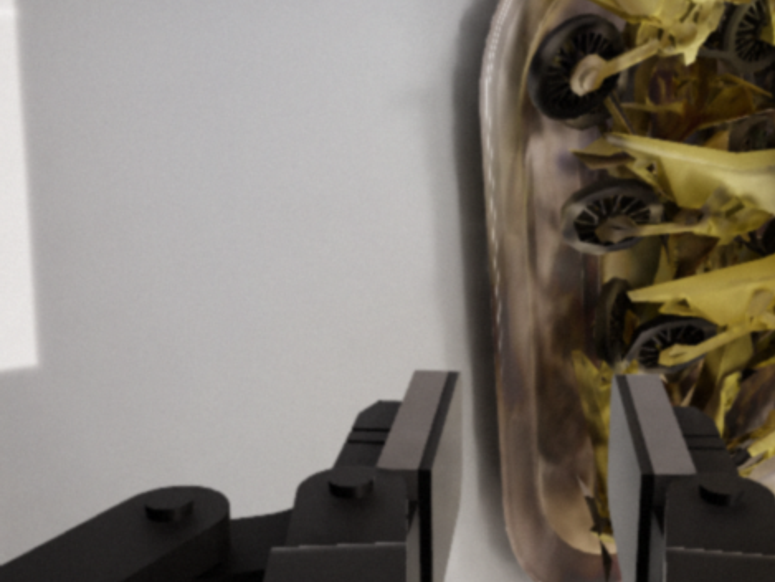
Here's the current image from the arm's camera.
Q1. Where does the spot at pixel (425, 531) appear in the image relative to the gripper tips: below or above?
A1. below

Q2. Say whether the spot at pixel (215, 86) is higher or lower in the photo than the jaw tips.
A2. higher

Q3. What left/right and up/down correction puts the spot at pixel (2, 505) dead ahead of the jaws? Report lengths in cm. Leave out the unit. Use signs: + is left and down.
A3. [15.7, 8.0]

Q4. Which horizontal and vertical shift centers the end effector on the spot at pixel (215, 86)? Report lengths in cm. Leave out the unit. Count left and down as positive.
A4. [9.9, -3.6]

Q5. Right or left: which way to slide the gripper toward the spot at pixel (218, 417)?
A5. left

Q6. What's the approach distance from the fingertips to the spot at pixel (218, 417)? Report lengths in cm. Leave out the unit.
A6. 17.7

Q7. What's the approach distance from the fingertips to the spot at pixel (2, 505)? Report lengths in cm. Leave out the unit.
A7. 13.6

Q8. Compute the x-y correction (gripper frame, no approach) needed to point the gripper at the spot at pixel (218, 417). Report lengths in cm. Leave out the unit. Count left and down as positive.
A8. [10.5, 7.0]

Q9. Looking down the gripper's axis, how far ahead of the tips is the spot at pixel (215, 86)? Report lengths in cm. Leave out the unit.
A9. 18.5

